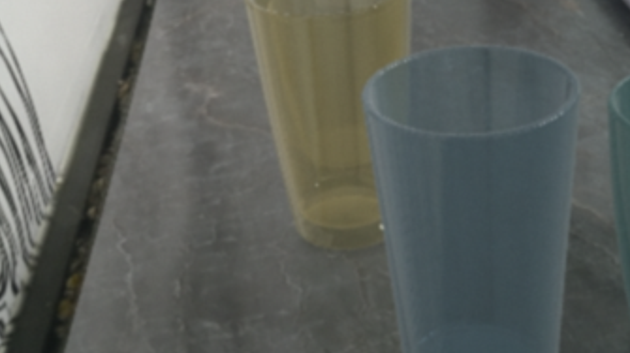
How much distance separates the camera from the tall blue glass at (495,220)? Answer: Approximately 461 millimeters.
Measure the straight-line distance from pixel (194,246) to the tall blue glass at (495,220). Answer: Approximately 236 millimeters.
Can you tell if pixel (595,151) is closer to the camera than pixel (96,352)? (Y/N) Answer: N.
